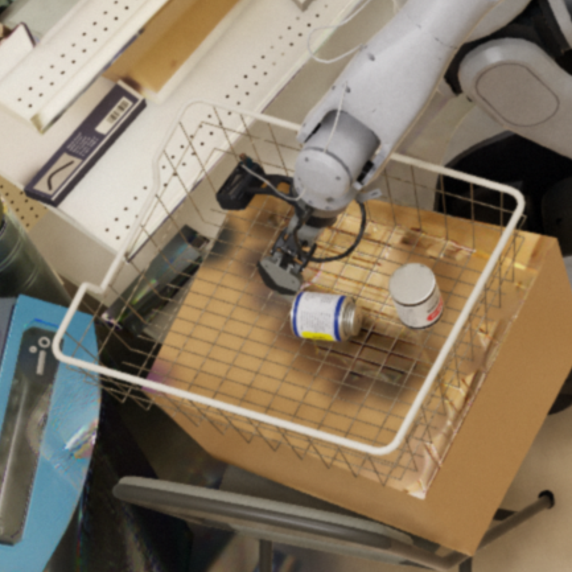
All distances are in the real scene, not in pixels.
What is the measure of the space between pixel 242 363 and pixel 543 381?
46.4 cm

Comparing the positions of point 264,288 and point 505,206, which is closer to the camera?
point 264,288

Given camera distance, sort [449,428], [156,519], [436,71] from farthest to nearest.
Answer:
[156,519] → [449,428] → [436,71]

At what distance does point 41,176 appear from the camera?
3.265 meters

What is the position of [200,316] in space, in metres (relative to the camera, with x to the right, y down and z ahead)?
(-0.128, 0.045, 2.731)

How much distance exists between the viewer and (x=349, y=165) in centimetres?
217.0

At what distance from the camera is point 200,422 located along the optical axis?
2.636m

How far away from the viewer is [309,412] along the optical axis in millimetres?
2601

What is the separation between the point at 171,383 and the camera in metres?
2.685

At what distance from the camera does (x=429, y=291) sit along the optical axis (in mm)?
2547

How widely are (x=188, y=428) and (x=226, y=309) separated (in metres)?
0.211

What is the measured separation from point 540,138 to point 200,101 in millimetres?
557

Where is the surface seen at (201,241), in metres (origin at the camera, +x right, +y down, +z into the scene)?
(-0.164, -0.087, 3.552)

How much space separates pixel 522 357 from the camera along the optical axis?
2.664 metres

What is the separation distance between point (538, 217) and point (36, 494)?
1.238 metres

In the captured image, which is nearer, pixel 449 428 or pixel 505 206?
pixel 449 428

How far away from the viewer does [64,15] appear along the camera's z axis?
3027mm
